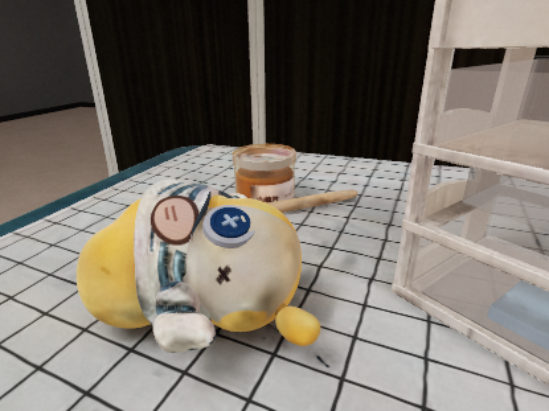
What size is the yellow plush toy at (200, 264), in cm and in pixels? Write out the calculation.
True size ≈ 15.5 cm
Opposite edges: (76, 271), (301, 259)
Apparent size = sqrt((301 - 76)^2 + (271 - 259)^2) = 225 px
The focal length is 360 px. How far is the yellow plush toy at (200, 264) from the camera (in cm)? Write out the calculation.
Depth = focal length * true size / apparent size = 360 * 15.5 / 225 = 24.8 cm
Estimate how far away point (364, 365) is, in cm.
23.9
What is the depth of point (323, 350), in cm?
25.1
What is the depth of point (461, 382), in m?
0.225
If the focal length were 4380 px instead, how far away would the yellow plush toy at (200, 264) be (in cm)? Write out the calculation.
Depth = focal length * true size / apparent size = 4380 * 15.5 / 225 = 301.7 cm
